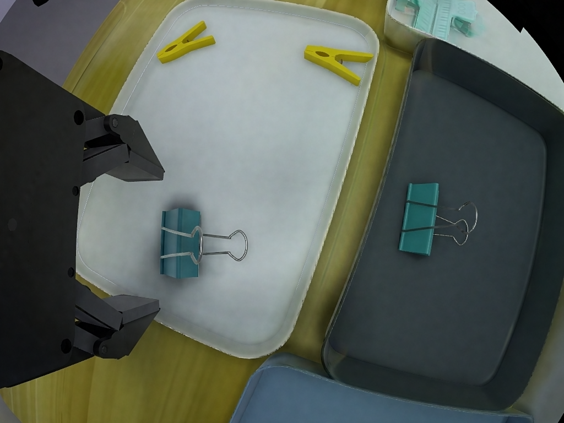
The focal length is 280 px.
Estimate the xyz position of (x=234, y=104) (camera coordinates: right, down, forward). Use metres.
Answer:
(-0.040, -0.089, 0.224)

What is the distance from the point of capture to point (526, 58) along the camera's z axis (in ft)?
0.69

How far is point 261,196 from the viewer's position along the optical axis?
0.21m

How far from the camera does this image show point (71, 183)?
2.65 inches

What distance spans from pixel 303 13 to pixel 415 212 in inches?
8.28

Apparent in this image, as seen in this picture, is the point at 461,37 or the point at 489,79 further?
the point at 461,37

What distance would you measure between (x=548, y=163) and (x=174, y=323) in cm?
37.5

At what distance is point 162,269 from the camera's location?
0.670ft

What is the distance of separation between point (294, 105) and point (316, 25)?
0.10 m

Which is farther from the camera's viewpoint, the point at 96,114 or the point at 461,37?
the point at 461,37

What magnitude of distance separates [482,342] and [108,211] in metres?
0.35

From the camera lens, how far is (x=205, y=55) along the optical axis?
0.768ft

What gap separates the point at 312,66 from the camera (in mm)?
224

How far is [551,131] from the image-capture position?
0.18 meters

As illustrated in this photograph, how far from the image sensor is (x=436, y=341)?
0.19m

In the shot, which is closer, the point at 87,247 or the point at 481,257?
the point at 481,257

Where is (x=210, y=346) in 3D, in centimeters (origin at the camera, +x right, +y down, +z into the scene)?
(-5.2, 9.9, 18.8)
